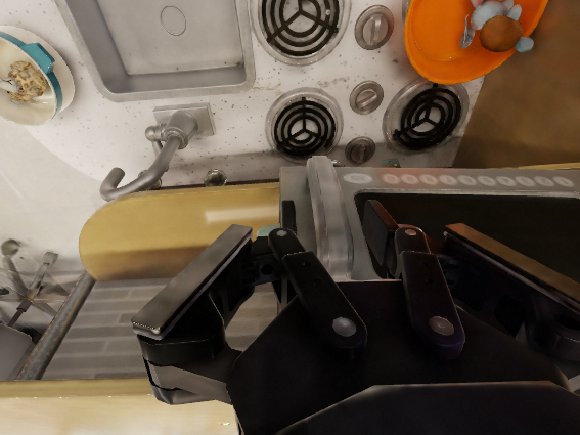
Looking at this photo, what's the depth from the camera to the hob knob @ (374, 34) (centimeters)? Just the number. 38.5
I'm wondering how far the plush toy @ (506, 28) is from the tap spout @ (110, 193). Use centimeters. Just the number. 51.0
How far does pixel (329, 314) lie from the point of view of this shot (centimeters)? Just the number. 7.8
